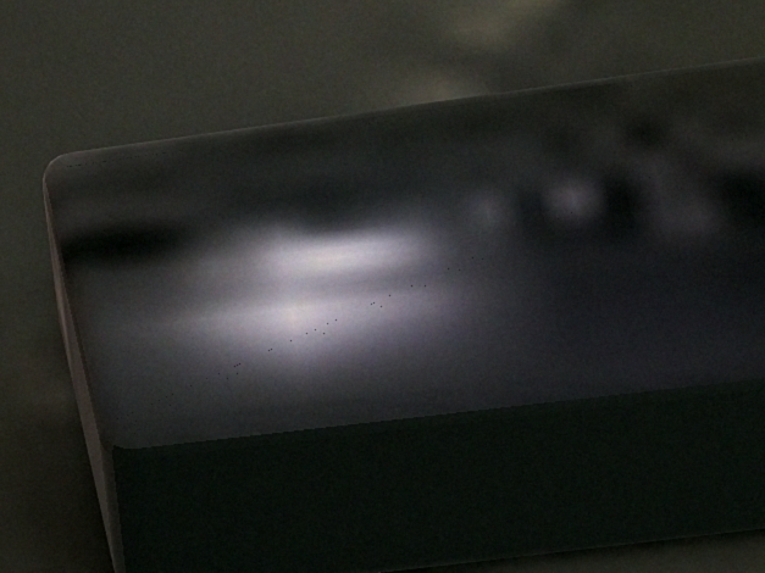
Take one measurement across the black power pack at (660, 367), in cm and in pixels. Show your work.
Actual size ≈ 5.8 cm
Edge pixels: (627, 74), (680, 537)
Size in pixels = √((680 - 627)² + (537 - 74)²) = 466 px
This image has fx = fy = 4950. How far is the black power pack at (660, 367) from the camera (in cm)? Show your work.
Depth = focal length · actual size / size in pixels = 4950 · 5.8 / 466 = 61.6 cm
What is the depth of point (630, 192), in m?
0.596
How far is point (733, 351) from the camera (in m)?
0.577
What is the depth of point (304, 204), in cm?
59.4
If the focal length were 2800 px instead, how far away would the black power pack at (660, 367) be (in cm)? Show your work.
Depth = focal length · actual size / size in pixels = 2800 · 5.8 / 466 = 34.8 cm
